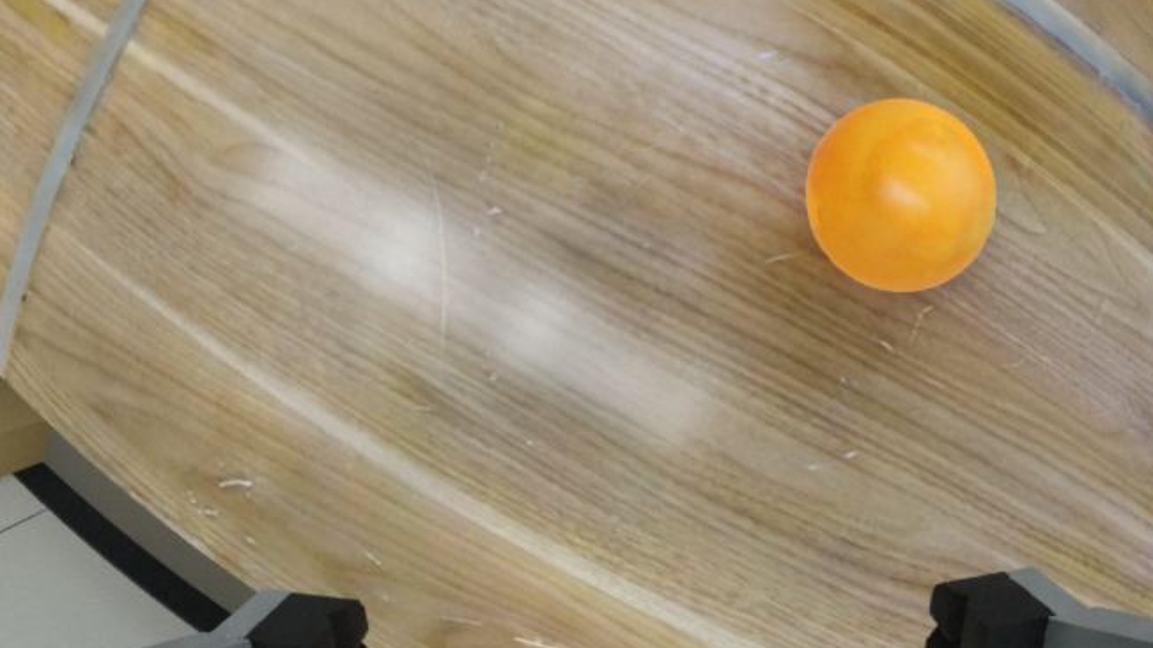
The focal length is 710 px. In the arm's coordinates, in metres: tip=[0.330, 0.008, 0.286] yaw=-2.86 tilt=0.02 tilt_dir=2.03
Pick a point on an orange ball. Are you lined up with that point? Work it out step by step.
Orange ball: at (893, 234)
Spot straight below the gripper: (641, 373)
Gap right in the picture ≈ 0.090 m
Gap up in the picture ≈ 0.058 m
Picture right, in the arm's axes = (cos(yaw), sin(yaw)) = (cos(-2.86), sin(-2.86)) = (-0.961, -0.278)
Picture up, in the arm's axes = (-sin(yaw), cos(yaw)) = (0.278, -0.961)
Move = gap right · picture right + gap up · picture up = 0.090 · (-0.961, -0.278) + 0.058 · (0.278, -0.961) = (-0.070, -0.081) m
Target = tip + move = (0.330, 0.008) + (-0.070, -0.081) = (0.260, -0.073) m
Distance to move = √((-0.070)² + (-0.081)²) = 0.107 m
Lined up (within 0.02 m)? 0.107 ≥ 0.02, so no
